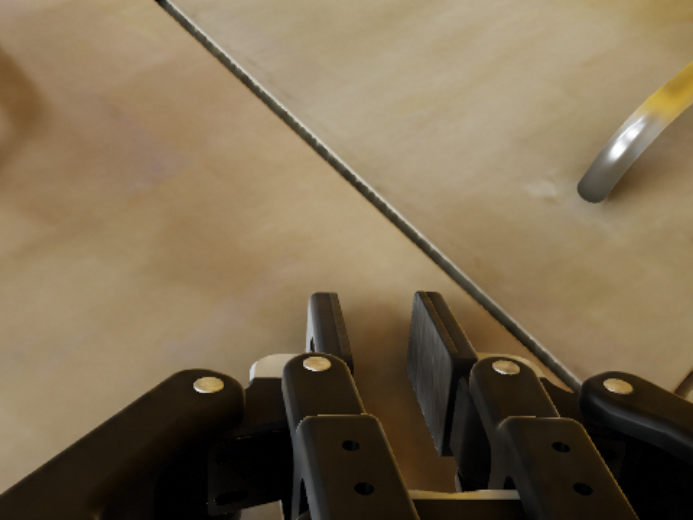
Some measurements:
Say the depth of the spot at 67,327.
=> 6.7 inches
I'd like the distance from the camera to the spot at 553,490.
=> 3.6 inches
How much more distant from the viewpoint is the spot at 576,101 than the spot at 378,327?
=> 1.9 inches
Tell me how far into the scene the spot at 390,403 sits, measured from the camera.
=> 6.7 inches
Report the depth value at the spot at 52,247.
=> 7.1 inches
